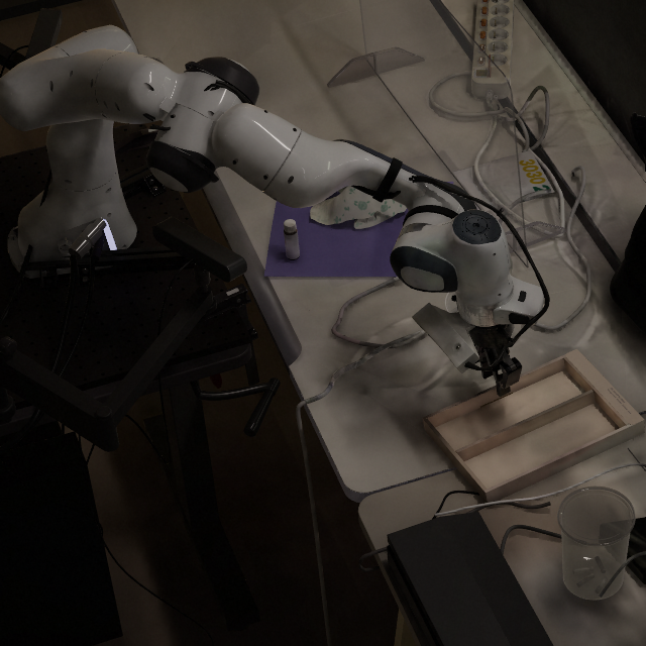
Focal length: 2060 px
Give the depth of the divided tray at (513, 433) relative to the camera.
324 centimetres
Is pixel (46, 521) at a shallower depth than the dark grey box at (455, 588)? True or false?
False
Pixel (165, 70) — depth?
313 centimetres
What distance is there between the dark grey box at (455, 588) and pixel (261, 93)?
133 centimetres
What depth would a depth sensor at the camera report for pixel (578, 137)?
380 centimetres
